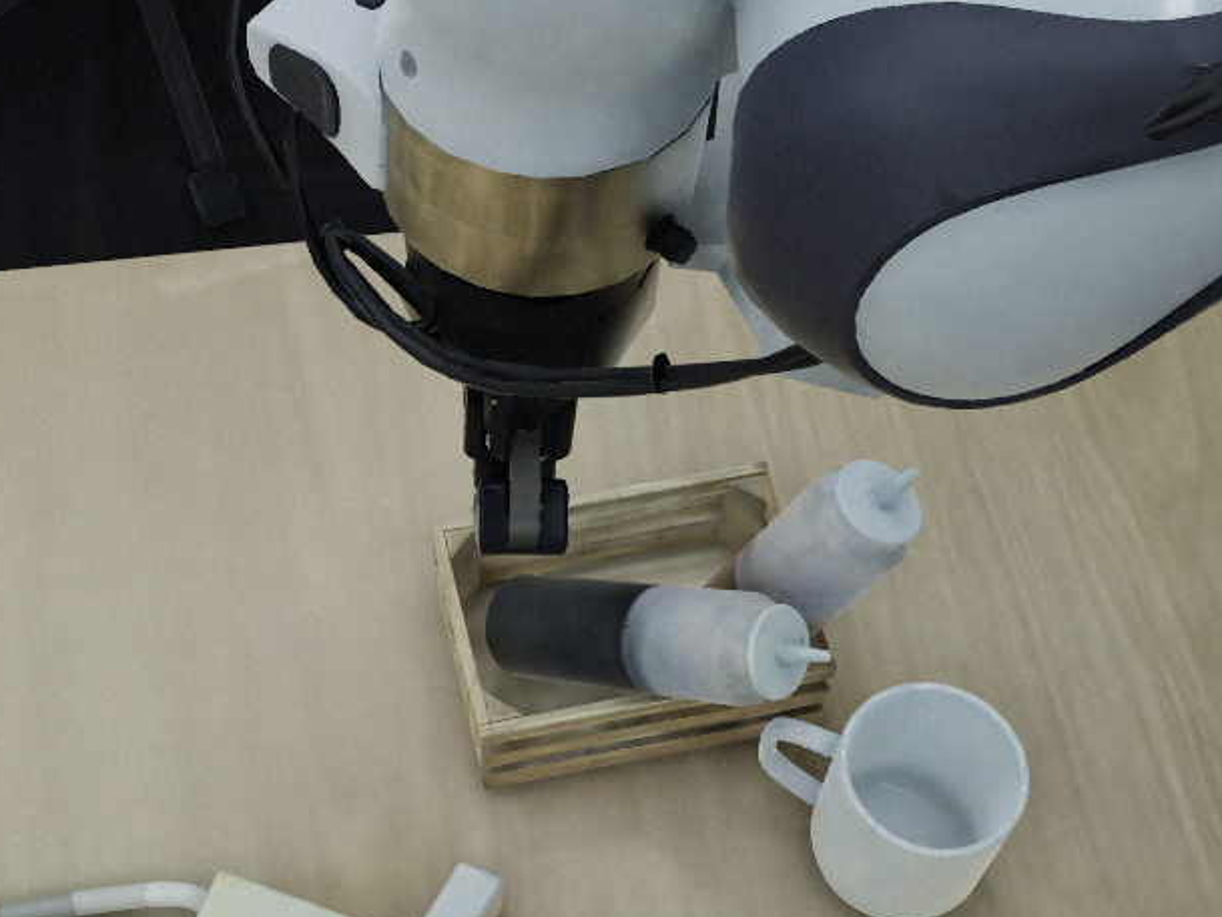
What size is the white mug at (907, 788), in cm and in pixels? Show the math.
Physical size ≈ 10.0 cm
Edge pixels: (813, 841), (1013, 730)
Apparent size = √((1013 − 813)² + (841 − 730)²) = 229 px
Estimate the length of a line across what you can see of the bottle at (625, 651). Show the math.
Physical size ≈ 4.7 cm
Edge pixels: (622, 690), (633, 581)
Apparent size = √((633 − 622)² + (690 − 581)²) = 110 px
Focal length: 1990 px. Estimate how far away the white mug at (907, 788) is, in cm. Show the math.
Depth = focal length × physical size ÷ apparent size = 1990 × 10.0 ÷ 229 = 86.9 cm
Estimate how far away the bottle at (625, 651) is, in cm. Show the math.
Depth = focal length × physical size ÷ apparent size = 1990 × 4.7 ÷ 110 = 85.0 cm
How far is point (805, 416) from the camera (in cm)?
100.7
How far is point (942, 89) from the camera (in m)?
0.375
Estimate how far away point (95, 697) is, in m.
0.938
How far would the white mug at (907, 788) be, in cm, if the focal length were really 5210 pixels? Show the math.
Depth = focal length × physical size ÷ apparent size = 5210 × 10.0 ÷ 229 = 227.5 cm
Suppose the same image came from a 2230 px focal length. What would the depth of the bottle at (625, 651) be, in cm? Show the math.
Depth = focal length × physical size ÷ apparent size = 2230 × 4.7 ÷ 110 = 95.3 cm
